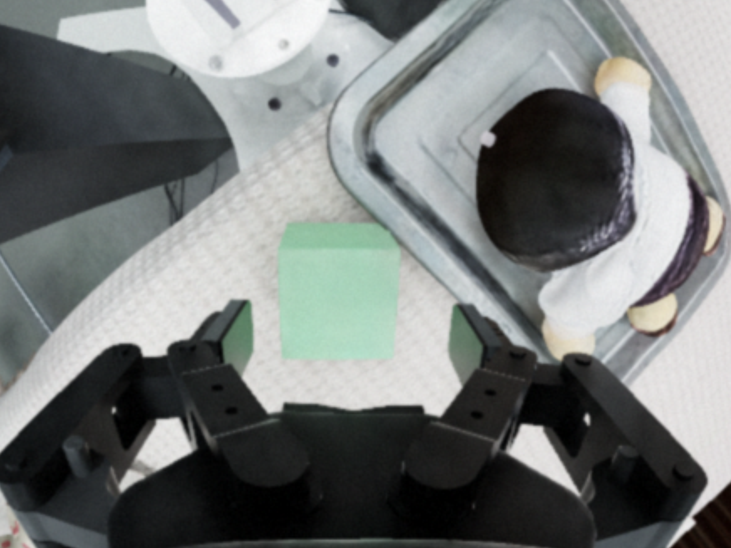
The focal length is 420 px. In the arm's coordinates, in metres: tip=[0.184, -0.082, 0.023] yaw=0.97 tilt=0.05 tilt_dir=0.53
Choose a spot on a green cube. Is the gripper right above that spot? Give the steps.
Green cube: at (322, 295)
Going straight down, the gripper lands at: (349, 305)
Offset right in the picture ≈ -0.011 m
Offset up in the picture ≈ 0.004 m
Picture right, in the arm's axes = (cos(yaw), sin(yaw)) = (cos(0.97), sin(0.97)) = (0.565, 0.825)
Picture up, in the arm's axes = (-sin(yaw), cos(yaw)) = (-0.825, 0.565)
Move = offset right × picture right + offset up × picture up = -0.011 × (0.565, 0.825) + 0.004 × (-0.825, 0.565) = (-0.010, -0.007) m
Target = tip + move = (0.184, -0.082) + (-0.010, -0.007) = (0.174, -0.089) m
Length of the move = √((-0.010)² + (-0.007)²) = 0.012 m
Lined up (within 0.02 m)? 0.012 < 0.02, so yes
